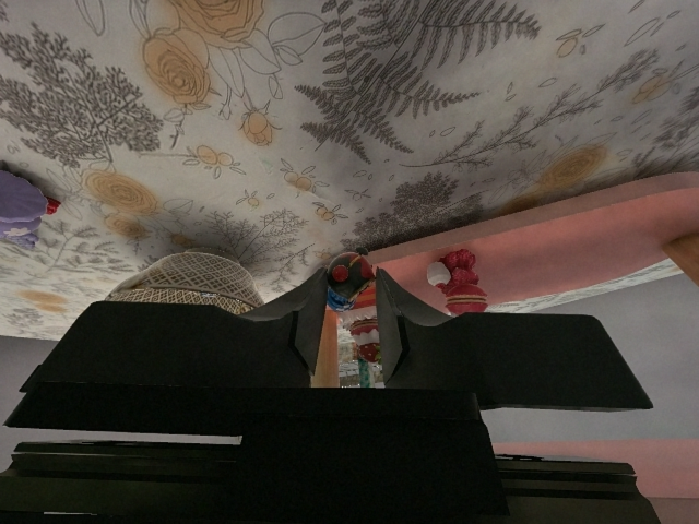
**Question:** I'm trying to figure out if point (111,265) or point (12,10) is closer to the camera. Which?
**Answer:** point (12,10)

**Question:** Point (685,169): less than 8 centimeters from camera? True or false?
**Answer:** False.

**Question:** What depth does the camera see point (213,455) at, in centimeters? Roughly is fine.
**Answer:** 3

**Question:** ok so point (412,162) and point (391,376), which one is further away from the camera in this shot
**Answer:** point (412,162)

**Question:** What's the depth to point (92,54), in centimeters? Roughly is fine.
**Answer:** 10

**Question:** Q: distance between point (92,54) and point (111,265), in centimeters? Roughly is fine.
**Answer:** 21

